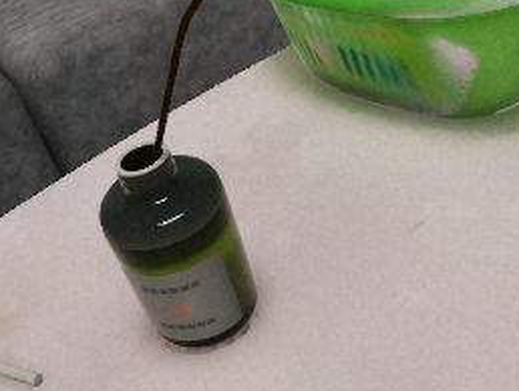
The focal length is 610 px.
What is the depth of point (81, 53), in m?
0.868
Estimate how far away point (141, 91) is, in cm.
95.0
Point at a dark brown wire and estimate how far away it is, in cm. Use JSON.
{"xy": [167, 87], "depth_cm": 22.3}
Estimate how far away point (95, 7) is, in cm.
91.3
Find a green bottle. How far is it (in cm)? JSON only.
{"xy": [167, 269], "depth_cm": 26.2}
